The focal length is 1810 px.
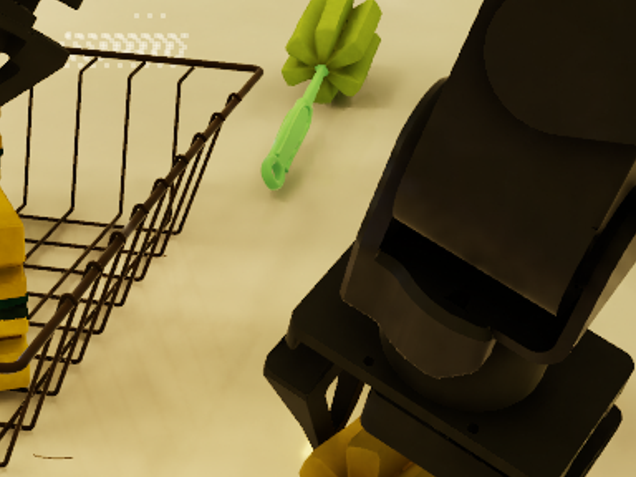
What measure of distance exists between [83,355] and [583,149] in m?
0.372

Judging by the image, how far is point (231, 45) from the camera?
1291mm

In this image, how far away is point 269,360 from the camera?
2.070 feet

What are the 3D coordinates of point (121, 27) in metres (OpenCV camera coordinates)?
(-0.145, -0.157, 1.330)

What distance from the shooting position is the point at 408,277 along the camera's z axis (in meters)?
0.564

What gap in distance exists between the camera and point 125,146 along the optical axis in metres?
0.980

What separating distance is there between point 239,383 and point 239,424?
0.038 m

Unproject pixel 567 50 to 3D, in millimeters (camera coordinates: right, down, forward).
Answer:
(67, -51, 491)

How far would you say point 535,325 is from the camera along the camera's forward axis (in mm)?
560

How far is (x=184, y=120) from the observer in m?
1.142

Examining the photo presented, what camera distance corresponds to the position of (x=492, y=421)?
0.596 meters

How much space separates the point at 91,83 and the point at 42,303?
1.173 ft

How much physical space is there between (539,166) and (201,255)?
44.8 centimetres

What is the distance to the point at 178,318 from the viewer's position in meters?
0.876

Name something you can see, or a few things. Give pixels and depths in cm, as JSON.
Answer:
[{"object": "green bottle brush", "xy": [348, 38], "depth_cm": 115.8}, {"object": "black wire rack", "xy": [138, 219], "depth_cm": 78.1}]
